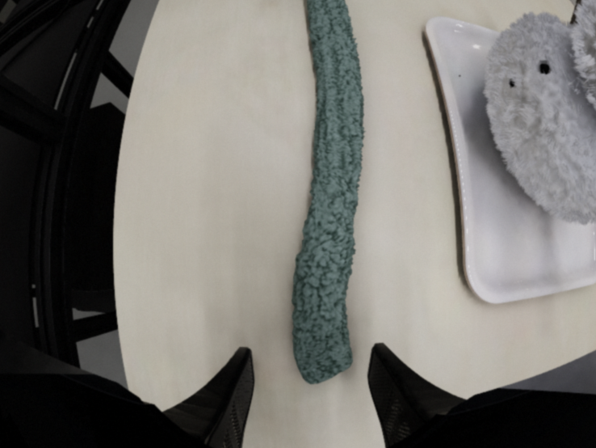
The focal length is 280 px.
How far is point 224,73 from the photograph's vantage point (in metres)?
0.205

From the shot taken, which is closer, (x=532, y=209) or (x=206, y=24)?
(x=532, y=209)

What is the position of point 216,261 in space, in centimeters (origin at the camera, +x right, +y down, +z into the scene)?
(-5.6, 2.6, 18.5)

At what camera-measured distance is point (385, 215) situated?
7.25 inches

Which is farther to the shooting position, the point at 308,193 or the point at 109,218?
the point at 109,218

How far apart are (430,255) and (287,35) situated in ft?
0.709

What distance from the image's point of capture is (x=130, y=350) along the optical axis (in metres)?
0.178

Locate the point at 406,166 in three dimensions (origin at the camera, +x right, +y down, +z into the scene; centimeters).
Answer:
(7.8, -4.2, 18.8)

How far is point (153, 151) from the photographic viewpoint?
0.198 meters

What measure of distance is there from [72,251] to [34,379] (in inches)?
23.09

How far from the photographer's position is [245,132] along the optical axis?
196mm

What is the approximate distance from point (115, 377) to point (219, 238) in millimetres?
1184

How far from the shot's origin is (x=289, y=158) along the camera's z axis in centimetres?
19.2

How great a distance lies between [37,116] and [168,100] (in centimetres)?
14.3

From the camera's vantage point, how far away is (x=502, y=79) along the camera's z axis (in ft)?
0.434

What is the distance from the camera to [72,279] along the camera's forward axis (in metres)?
0.411

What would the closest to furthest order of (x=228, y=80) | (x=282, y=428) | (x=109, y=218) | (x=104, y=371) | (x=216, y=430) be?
(x=216, y=430) < (x=282, y=428) < (x=228, y=80) < (x=109, y=218) < (x=104, y=371)
